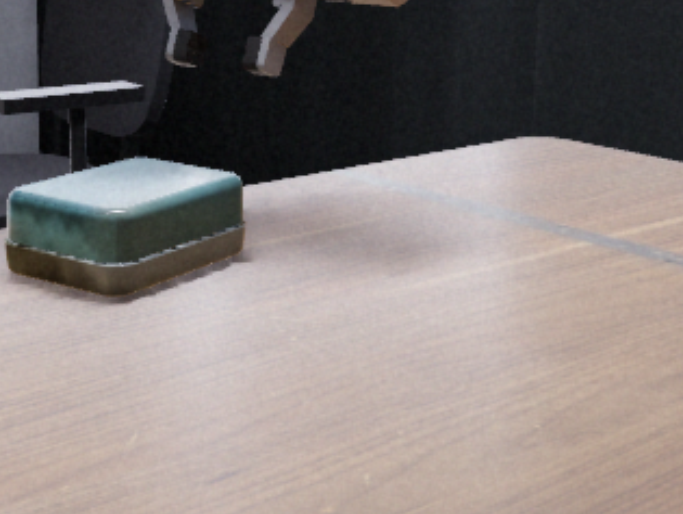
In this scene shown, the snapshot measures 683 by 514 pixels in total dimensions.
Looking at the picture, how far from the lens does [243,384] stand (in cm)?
56.6

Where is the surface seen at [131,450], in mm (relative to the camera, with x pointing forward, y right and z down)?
(500, -75, 69)

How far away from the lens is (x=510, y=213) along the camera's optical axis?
855 millimetres

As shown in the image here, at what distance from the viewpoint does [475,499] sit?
47.5 cm

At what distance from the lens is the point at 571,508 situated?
0.472 meters

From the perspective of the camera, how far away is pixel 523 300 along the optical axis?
68.9 centimetres

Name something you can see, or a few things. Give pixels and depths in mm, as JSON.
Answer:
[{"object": "teal box", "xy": [72, 222], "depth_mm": 665}]

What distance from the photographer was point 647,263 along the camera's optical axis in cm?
75.9

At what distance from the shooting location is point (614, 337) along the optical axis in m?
0.641

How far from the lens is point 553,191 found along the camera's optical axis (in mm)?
913

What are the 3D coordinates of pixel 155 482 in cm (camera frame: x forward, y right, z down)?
(47.6, -6.3, 7.7)
